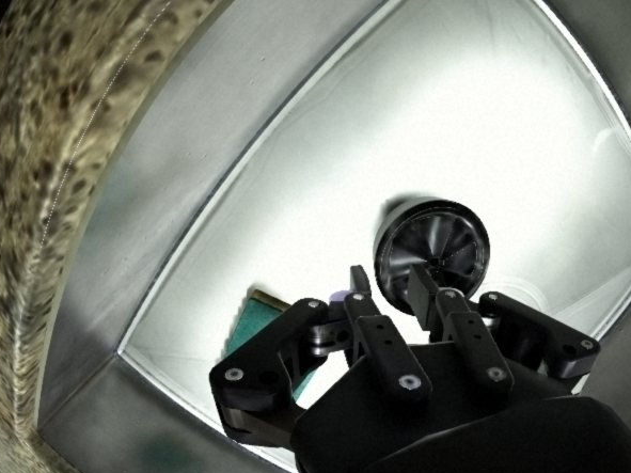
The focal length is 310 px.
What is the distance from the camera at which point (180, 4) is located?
0.191 feet

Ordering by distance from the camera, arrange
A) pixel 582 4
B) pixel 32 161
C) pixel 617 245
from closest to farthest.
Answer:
pixel 32 161 → pixel 582 4 → pixel 617 245

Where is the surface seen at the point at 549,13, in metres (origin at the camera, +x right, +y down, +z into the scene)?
(0.191, -0.186, 0.160)

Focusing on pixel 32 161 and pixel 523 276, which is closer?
pixel 32 161

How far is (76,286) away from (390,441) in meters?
0.136

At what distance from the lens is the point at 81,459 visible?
161mm

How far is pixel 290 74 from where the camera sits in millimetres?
163

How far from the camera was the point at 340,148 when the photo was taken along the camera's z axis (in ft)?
0.697

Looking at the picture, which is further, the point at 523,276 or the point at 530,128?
the point at 523,276

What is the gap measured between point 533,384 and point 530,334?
34mm

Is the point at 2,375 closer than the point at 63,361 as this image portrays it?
Yes

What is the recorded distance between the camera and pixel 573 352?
0.250ft

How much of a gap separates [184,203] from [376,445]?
16.7 centimetres

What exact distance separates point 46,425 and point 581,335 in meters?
0.352

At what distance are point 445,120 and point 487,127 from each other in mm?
35

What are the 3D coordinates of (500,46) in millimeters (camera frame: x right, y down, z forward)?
(140, -147, 180)

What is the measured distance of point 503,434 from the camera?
33mm

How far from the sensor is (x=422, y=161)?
21.1cm

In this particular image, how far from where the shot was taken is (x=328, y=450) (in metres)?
0.058

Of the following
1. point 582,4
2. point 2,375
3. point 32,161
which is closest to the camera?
point 32,161

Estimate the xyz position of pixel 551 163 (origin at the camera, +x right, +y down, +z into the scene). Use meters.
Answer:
(0.192, -0.060, 0.200)

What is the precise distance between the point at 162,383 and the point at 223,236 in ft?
0.623

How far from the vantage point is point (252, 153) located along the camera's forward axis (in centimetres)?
21.4
